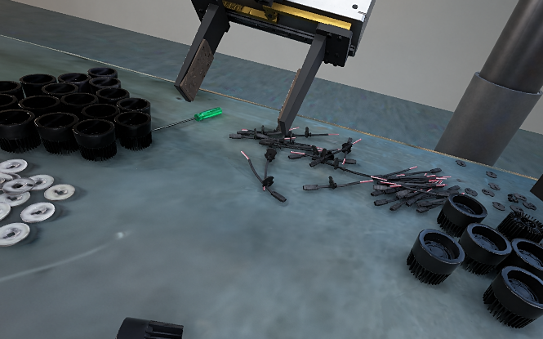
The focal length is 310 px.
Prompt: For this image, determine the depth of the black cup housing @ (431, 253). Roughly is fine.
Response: Around 38 cm.

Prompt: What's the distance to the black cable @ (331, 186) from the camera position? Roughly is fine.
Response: Around 55 cm.

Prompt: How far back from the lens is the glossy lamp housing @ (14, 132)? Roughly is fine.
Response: Around 49 cm.

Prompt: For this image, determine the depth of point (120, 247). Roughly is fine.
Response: Around 39 cm.

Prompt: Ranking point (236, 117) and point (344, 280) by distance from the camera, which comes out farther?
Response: Point (236, 117).

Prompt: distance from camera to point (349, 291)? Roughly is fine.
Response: Around 38 cm.

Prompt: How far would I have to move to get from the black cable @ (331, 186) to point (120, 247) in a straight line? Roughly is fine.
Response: Around 35 cm.

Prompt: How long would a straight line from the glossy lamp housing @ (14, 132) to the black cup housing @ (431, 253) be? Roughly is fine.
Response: Around 63 cm.

